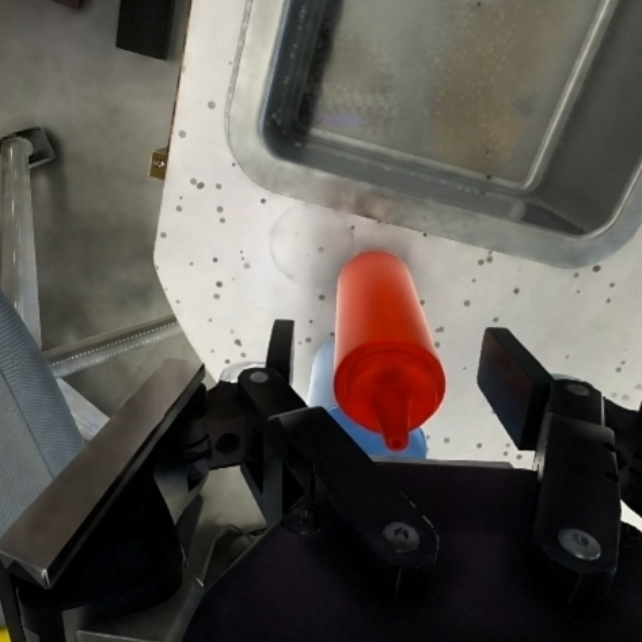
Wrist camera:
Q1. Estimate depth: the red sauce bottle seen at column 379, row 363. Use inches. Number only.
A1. 5.7

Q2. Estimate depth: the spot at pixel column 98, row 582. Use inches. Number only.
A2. 2.7

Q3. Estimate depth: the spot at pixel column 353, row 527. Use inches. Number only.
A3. 2.9

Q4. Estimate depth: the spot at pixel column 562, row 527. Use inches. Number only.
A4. 3.0

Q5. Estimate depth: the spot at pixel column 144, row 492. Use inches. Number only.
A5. 3.4

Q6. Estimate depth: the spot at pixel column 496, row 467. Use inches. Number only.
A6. 3.9

